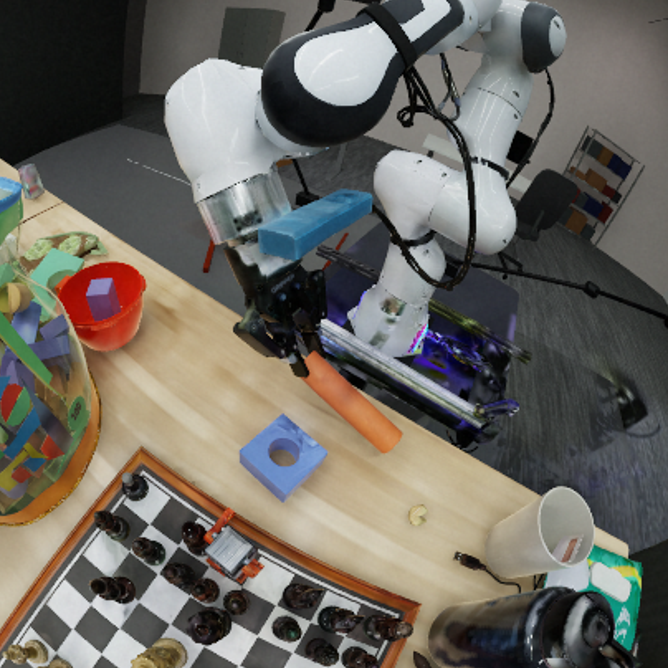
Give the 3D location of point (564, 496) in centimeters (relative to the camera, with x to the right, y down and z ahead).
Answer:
(28.5, 19.7, 33.4)

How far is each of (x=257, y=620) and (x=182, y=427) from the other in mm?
251

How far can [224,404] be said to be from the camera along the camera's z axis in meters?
0.45

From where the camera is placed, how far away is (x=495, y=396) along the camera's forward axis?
74.8 cm

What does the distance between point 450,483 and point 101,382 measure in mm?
508

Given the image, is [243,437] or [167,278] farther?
[167,278]

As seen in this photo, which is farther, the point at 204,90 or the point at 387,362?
the point at 387,362

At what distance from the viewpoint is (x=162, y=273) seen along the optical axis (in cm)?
59.1

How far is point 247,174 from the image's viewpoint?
285 mm

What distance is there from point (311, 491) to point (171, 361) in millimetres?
270

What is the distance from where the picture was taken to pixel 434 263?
1.918ft

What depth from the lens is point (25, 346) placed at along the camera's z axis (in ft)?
0.74

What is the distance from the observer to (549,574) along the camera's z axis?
0.33 m

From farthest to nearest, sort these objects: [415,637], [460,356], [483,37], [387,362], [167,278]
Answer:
[460,356], [387,362], [167,278], [483,37], [415,637]

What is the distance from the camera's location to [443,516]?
0.40 m

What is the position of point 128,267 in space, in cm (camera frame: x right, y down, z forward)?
(-31.9, -10.6, 47.4)

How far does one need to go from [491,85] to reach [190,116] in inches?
17.58
